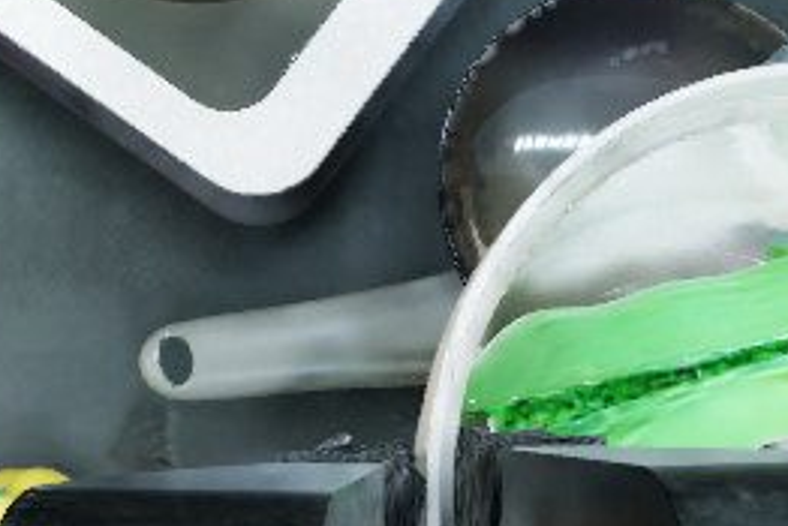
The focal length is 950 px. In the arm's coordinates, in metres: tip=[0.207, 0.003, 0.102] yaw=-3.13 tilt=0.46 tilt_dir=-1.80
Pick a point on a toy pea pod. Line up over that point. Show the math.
Toy pea pod: at (539, 347)
Spot straight below the gripper: (354, 469)
Error right in the image ~ 0.019 m
Error up in the image ~ 0.020 m
Image right, in the arm's axes = (cos(yaw), sin(yaw)) = (cos(-3.13), sin(-3.13)) = (-1.000, -0.012)
Image up, in the arm's axes = (-sin(yaw), cos(yaw)) = (0.012, -1.000)
Move = error right * image right + error up * image up = 0.019 * (-1.000, -0.012) + 0.020 * (0.012, -1.000) = (-0.019, -0.020) m
Target = tip + move = (0.207, 0.003) + (-0.019, -0.020) = (0.188, -0.017) m
Distance to move = sqrt((-0.019)**2 + (-0.020)**2) = 0.028 m
Lined up to begin with (within 0.02 m)? 0.028 >= 0.02, so no
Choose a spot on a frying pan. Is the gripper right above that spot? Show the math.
Frying pan: at (236, 350)
Spot straight below the gripper: (354, 469)
Error right in the image ~ -0.032 m
Error up in the image ~ 0.028 m
Image right, in the arm's axes = (cos(yaw), sin(yaw)) = (cos(-3.13), sin(-3.13)) = (-1.000, -0.012)
Image up, in the arm's axes = (-sin(yaw), cos(yaw)) = (0.012, -1.000)
Move = error right * image right + error up * image up = -0.032 * (-1.000, -0.012) + 0.028 * (0.012, -1.000) = (0.032, -0.028) m
Target = tip + move = (0.207, 0.003) + (0.032, -0.028) = (0.239, -0.025) m
Distance to move = sqrt(0.032**2 + (-0.028)**2) = 0.043 m
Lined up (within 0.02 m)? 0.043 >= 0.02, so no
